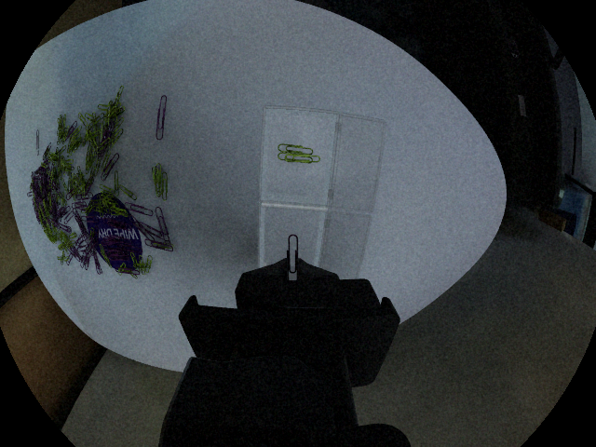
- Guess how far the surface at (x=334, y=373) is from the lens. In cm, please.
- 6.7 cm from the camera.
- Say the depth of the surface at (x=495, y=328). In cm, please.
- I'd estimate 27.2 cm.
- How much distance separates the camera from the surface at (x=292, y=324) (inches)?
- Around 3.3 in.
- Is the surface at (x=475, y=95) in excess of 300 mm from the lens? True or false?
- true
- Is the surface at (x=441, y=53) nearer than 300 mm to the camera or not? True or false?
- false
